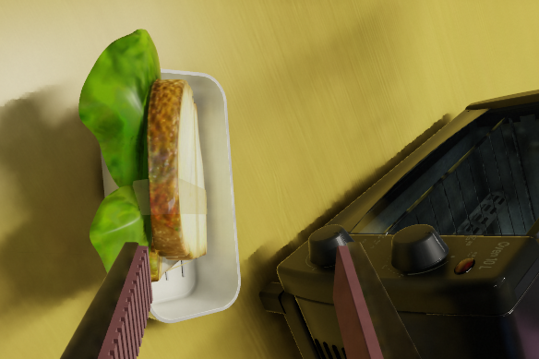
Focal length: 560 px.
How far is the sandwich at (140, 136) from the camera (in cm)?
27.6
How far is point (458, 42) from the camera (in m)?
0.676
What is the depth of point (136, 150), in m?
0.272
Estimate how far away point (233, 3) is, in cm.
44.7
